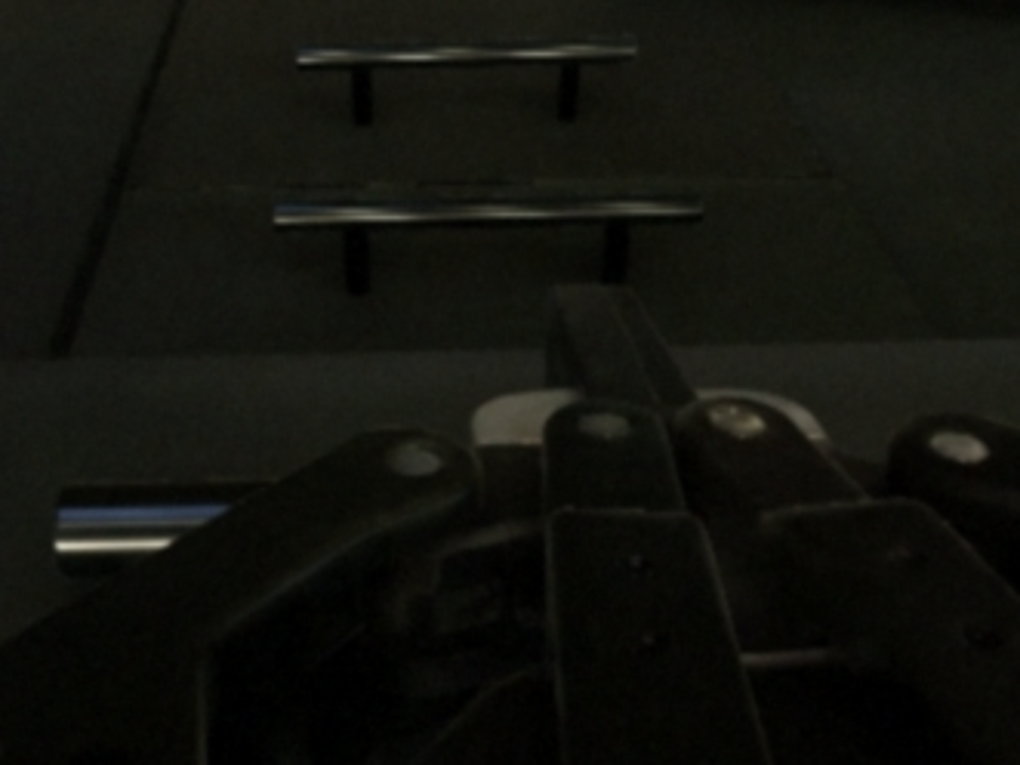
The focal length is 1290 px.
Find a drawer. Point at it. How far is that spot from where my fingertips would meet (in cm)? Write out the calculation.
Where the fingertips would meet: pixel (587, 358), depth ≈ 16.8 cm
Drawer: pixel (269, 38), depth ≈ 69.2 cm
Ahead = object depth - fingertip depth = 69.2 - 16.8 = 52.4 cm
Right of the fingertips ≈ -8.2 cm
Down from the fingertips ≈ -11.5 cm
Total distance = √(ahead² + right² + down²) = √(52.4² + (-8.2)² + (-11.5)²) = 54.3 cm
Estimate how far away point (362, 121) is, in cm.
59.7
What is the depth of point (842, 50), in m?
0.662
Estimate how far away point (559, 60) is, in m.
0.580
